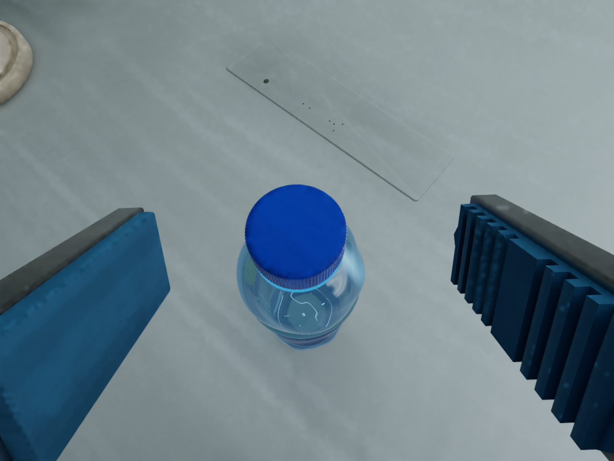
Along the camera's viewing axis, the spot at (601, 247) is 35.1 cm out.
The estimated depth of the spot at (466, 192) from the camera is 37.7 cm.
The camera depth at the spot at (487, 252) is 6.8 cm.
